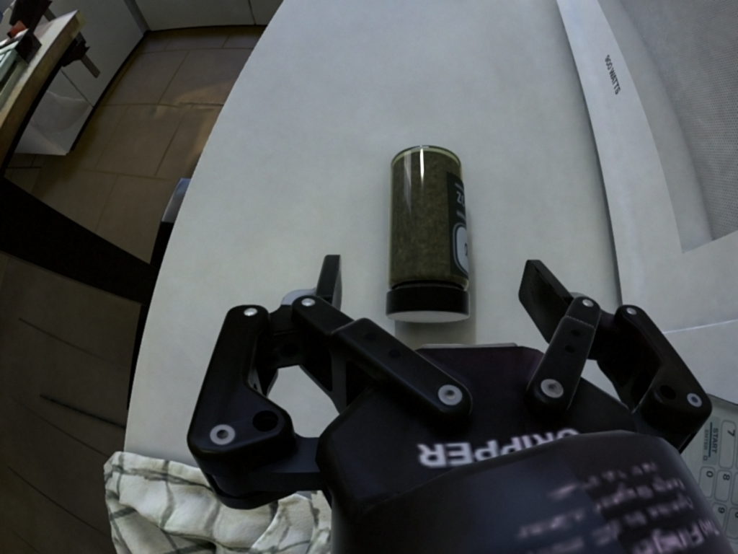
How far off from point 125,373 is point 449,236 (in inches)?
43.53

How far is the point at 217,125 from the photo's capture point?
9.42 inches

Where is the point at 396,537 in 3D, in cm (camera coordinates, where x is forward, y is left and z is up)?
(4.0, -0.4, -3.5)

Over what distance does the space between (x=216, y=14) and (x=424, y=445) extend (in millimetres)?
1629

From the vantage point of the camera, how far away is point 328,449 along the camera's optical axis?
0.230ft

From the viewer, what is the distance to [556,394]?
2.87 inches

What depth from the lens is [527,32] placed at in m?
0.278

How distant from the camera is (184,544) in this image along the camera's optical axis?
0.543 feet

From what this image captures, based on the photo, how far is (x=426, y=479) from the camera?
0.205 feet

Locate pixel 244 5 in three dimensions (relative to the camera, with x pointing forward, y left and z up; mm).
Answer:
(1054, 478, 1043)

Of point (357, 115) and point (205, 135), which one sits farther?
point (205, 135)

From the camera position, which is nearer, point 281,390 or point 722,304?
point 722,304

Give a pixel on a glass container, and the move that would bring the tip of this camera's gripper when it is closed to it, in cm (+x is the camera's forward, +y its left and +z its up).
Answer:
(419,248), offset (0.2, 0.6, 0.7)

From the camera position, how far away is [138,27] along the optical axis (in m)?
1.105

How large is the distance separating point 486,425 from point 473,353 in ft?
0.088

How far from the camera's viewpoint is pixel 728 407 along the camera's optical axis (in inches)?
4.07

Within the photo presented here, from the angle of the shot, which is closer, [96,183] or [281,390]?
[281,390]

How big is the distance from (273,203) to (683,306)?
254 millimetres
